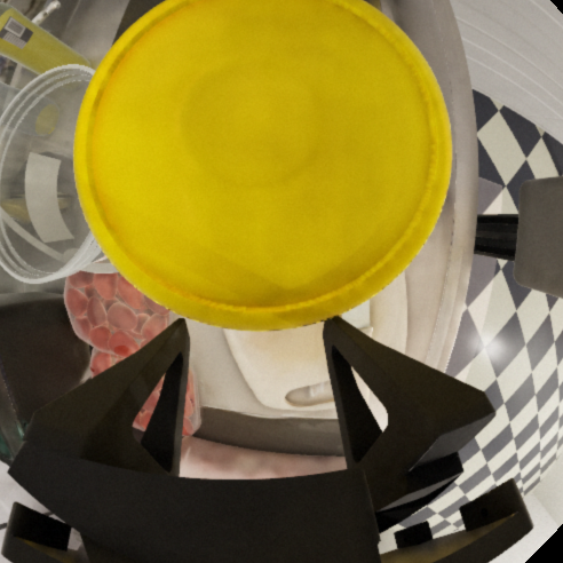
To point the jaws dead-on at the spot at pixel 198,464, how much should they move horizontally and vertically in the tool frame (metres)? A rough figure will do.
Left by 0.08 m; down by 0.30 m.
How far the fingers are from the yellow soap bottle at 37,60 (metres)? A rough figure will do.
Roughly 0.41 m.
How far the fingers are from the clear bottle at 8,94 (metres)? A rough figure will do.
Roughly 0.41 m.
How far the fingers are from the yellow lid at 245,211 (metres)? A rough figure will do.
Roughly 0.05 m.
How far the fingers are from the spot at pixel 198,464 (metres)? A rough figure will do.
Roughly 0.31 m.
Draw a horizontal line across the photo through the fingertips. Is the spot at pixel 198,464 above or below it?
Below.
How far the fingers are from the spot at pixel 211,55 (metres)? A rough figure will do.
Roughly 0.12 m.
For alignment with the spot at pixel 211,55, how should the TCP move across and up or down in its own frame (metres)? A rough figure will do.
Left by 0.02 m; up by 0.11 m.
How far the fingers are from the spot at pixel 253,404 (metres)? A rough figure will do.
Roughly 0.28 m.
